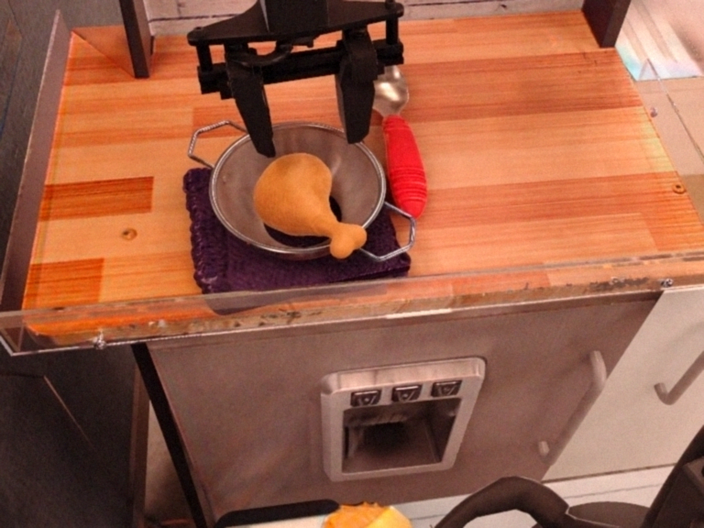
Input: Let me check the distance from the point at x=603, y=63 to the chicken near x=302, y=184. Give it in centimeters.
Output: 26.7
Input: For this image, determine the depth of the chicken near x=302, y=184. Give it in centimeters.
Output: 38.8
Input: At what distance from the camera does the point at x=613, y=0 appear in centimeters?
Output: 50.8
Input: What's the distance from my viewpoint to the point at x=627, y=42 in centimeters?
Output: 54.0
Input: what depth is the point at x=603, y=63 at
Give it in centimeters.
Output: 52.5
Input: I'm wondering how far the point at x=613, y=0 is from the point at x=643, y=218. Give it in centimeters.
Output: 16.7
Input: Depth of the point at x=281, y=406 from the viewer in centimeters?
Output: 54.3
